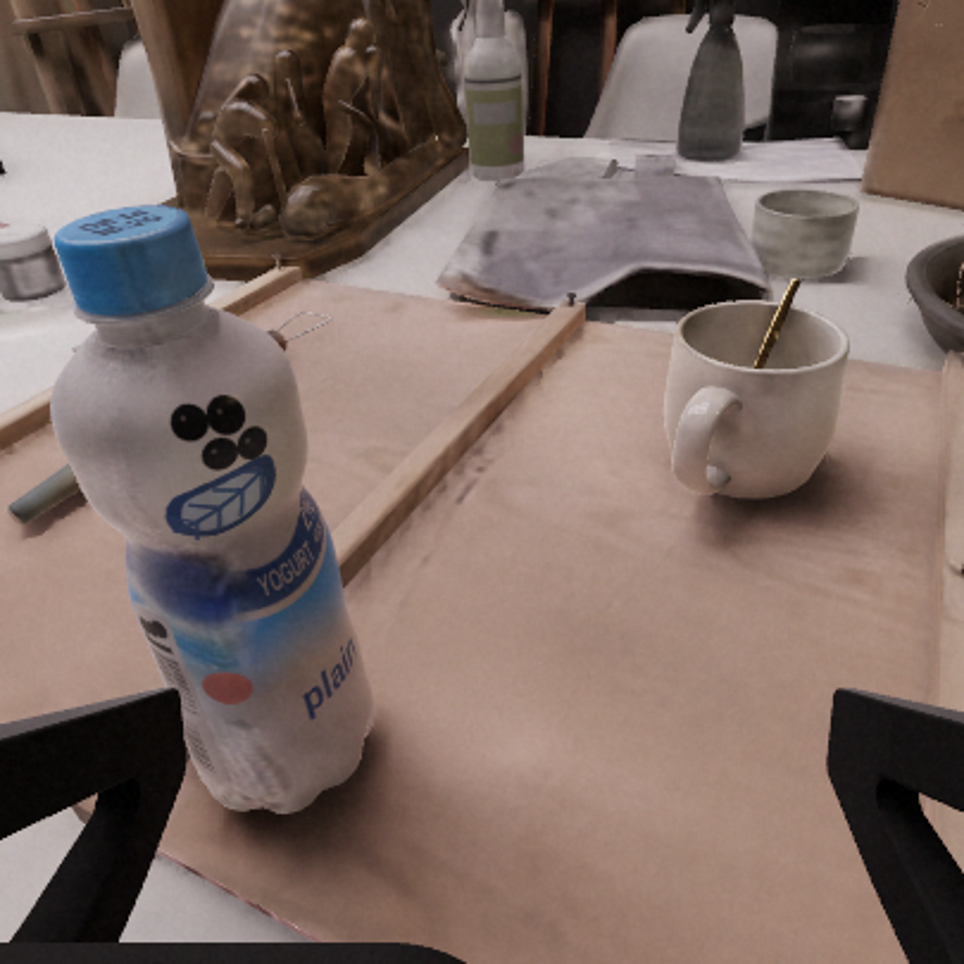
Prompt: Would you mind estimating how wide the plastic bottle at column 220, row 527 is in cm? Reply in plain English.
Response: About 5.7cm, judging by the image.

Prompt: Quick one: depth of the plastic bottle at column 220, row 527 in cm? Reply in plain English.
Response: Approximately 19.7cm.

